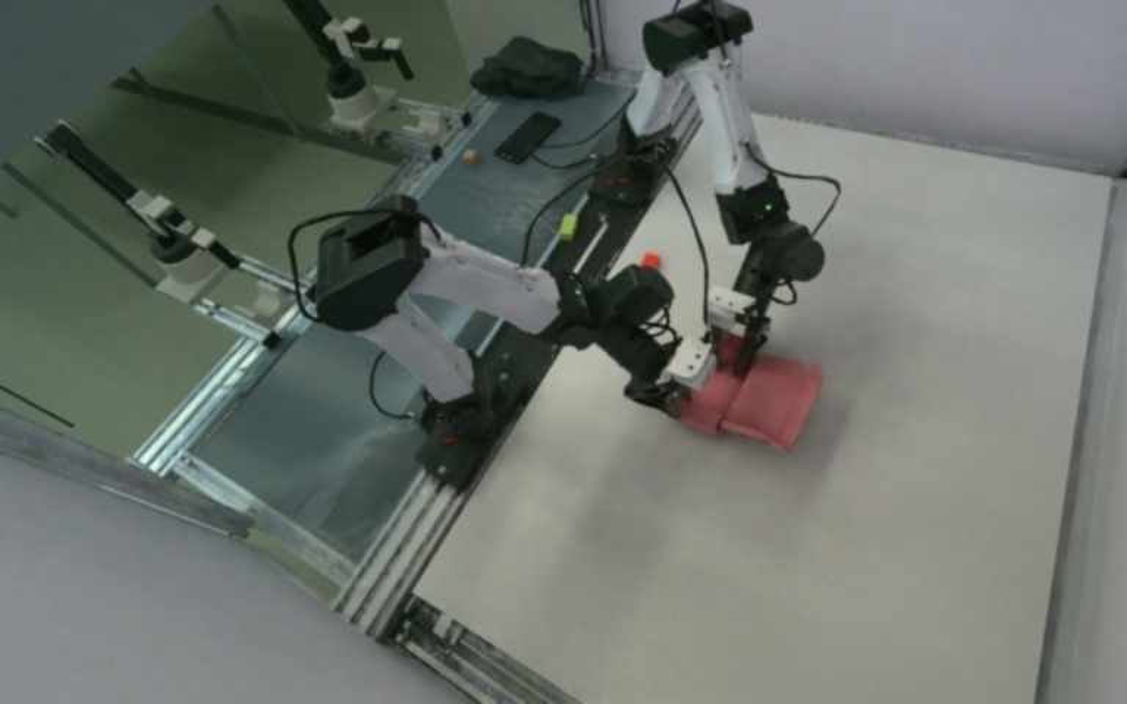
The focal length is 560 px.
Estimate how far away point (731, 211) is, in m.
0.776
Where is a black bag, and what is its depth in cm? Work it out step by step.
Pixel: (548, 77)
Edge pixels: (525, 99), (528, 38)
Span in the image = √((528 - 525)² + (99 - 38)²) = 61 px
True span ≈ 13.5 cm
Distance from the camera = focal length · true span / span in the image = 560 · 13.5 / 61 = 123.9 cm
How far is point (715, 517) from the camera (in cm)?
77.0
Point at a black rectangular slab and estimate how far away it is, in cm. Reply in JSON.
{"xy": [540, 125], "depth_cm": 126.5}
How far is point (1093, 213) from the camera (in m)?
0.918
